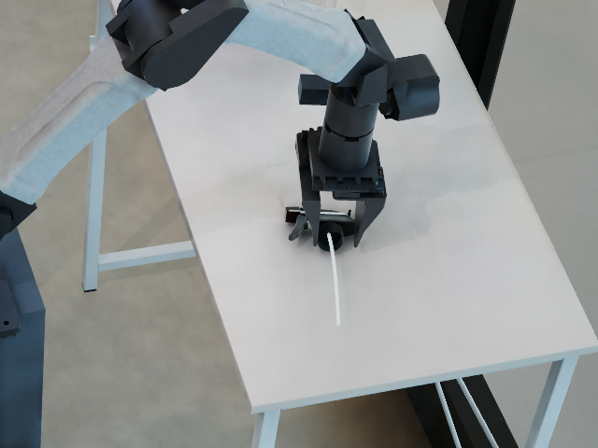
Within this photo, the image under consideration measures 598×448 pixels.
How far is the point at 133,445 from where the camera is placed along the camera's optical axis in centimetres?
315.6

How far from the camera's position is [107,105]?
2176mm

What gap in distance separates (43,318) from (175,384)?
926 millimetres

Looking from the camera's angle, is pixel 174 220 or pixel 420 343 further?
pixel 174 220

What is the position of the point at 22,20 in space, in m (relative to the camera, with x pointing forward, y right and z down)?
(3.720, -0.481, -0.356)

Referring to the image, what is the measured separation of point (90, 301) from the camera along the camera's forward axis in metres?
3.325

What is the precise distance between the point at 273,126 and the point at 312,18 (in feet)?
1.295

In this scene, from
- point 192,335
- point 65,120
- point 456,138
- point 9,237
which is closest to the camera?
point 65,120

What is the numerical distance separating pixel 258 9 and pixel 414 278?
45.1 cm

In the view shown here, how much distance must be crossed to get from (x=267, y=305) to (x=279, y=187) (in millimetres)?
182

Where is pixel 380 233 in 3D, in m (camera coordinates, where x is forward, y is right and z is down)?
(2.497, 0.096, 0.011)

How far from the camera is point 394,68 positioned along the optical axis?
2286mm

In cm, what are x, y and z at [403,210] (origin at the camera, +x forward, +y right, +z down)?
(252.6, 12.3, -1.6)

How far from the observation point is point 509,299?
2453mm

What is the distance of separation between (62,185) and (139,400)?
0.449 m

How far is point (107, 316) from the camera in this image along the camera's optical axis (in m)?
3.309

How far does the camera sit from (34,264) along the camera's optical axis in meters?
3.362

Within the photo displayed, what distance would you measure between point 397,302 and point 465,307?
7.9 cm

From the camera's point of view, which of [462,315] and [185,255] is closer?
[462,315]

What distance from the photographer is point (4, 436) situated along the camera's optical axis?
97.18 inches

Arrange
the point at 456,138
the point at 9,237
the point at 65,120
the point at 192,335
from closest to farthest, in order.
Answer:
1. the point at 65,120
2. the point at 9,237
3. the point at 456,138
4. the point at 192,335

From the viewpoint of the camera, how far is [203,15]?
2112 millimetres

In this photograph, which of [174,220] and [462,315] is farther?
[174,220]
